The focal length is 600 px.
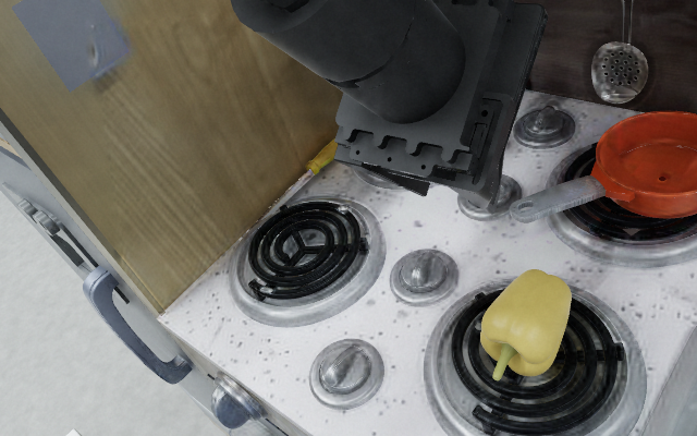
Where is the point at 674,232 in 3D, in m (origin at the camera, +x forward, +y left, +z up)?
(0.405, -0.222, -0.010)

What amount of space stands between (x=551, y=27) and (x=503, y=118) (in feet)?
0.92

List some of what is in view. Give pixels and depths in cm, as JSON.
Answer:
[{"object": "panel knob", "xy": [237, 409], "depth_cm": 48.8}, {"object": "yellow bell pepper", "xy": [516, 322], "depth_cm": 33.8}, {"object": "yellow handled utensil", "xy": [318, 161], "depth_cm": 57.4}, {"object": "orange container", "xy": [646, 164], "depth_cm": 44.9}, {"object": "hanging strainer ladle", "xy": [606, 87], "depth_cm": 51.1}]

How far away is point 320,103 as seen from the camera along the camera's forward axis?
1.870 feet

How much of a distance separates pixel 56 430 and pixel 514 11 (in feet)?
4.11

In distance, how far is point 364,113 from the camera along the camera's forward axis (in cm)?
31.1

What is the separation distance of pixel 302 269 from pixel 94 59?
0.21m

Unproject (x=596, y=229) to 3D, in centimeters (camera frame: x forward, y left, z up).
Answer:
(42.6, -17.7, -0.8)

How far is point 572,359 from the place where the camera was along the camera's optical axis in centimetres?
36.1

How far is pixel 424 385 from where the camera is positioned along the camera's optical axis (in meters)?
0.39

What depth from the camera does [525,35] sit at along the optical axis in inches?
11.69

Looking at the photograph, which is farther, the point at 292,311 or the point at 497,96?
the point at 292,311

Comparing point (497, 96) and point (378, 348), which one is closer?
point (497, 96)

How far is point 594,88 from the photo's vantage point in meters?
0.54

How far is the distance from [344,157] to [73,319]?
1295 mm

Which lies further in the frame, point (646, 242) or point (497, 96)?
point (646, 242)

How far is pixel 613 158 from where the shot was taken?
45.9 centimetres

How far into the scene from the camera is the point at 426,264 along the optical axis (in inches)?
17.47
